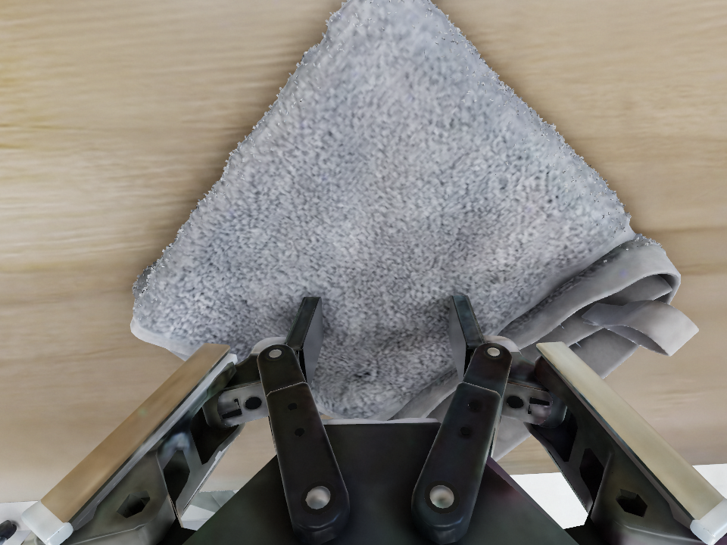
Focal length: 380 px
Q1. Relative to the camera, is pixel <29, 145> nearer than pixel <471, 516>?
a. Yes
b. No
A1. b. No

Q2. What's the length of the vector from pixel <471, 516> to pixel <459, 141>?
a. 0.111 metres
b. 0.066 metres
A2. a. 0.111 metres

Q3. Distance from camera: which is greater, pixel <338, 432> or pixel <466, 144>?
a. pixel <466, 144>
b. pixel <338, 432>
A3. a. pixel <466, 144>

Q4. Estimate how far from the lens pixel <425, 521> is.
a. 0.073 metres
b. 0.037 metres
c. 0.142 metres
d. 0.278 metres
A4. a. 0.073 metres

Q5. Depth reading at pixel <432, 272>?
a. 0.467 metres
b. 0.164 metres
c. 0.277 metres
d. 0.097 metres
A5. b. 0.164 metres

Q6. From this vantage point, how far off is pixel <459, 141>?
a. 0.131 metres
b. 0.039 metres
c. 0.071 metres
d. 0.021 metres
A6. a. 0.131 metres

